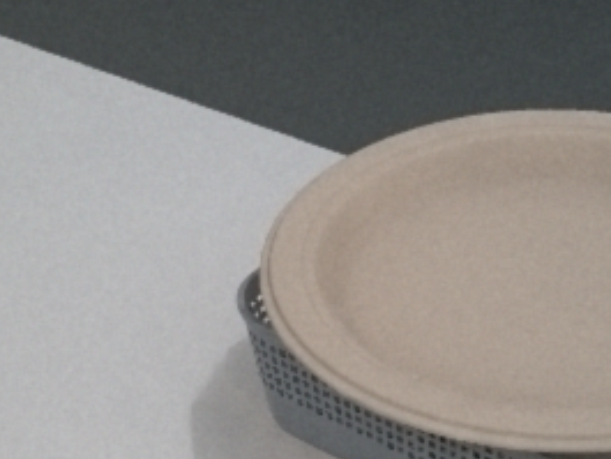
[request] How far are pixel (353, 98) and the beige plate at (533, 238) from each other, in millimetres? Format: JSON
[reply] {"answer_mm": 1765}
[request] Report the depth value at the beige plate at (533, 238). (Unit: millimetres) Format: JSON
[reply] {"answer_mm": 802}
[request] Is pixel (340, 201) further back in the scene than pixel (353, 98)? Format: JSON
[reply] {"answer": false}
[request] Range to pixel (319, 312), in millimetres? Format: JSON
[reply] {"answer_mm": 736}
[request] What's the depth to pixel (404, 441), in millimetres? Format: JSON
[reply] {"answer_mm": 743}
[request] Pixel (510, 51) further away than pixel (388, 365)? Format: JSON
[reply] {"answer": true}
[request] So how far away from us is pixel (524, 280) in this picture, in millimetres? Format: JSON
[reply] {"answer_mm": 777}
